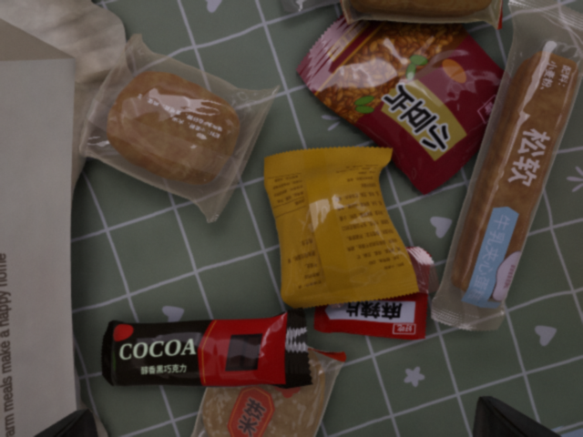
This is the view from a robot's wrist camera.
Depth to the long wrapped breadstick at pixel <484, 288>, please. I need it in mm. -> 263 mm
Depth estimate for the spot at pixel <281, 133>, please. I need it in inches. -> 11.6 in
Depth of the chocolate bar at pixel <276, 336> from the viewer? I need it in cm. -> 26.4 cm
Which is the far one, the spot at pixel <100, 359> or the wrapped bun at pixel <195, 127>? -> the spot at pixel <100, 359>
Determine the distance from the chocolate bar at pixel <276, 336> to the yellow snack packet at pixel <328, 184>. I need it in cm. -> 9.9 cm
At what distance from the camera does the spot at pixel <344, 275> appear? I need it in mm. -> 261 mm
